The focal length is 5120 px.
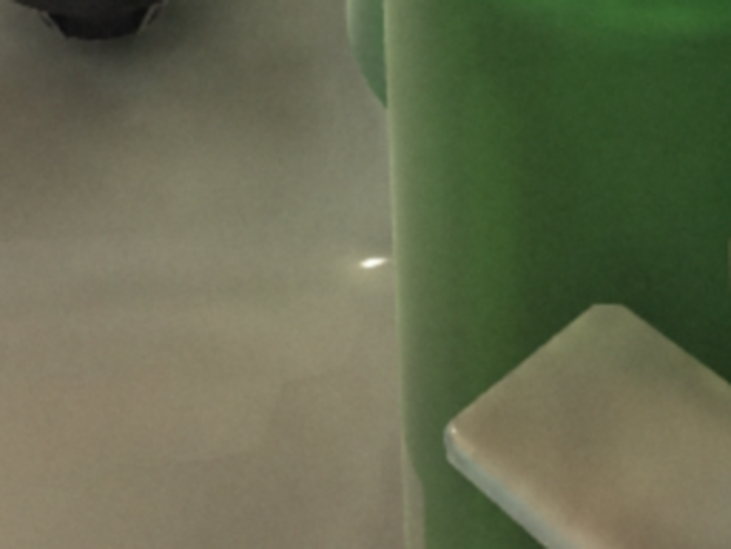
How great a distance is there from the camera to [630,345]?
72.9cm

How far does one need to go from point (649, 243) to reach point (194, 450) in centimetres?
25.2

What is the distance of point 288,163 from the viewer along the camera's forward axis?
3.287ft

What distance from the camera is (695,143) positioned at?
28.70 inches

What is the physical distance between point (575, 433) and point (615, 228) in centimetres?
4.1

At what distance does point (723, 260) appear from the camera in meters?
0.75

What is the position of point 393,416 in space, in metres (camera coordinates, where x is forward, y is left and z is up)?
(0.974, -0.005, -0.027)

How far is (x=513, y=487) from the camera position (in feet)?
2.33

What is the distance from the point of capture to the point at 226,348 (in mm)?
980

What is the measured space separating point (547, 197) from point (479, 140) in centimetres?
1.3

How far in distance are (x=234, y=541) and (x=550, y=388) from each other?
0.27 m

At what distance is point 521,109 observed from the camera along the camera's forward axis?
738 millimetres

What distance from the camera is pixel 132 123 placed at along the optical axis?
3.317 ft

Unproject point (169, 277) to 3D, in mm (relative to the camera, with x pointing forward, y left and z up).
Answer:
(983, 38, -1)

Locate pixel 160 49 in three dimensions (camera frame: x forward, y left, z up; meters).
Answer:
(1.025, 0.041, 0.045)

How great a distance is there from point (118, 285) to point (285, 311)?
33mm

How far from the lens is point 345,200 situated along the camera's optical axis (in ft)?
3.25
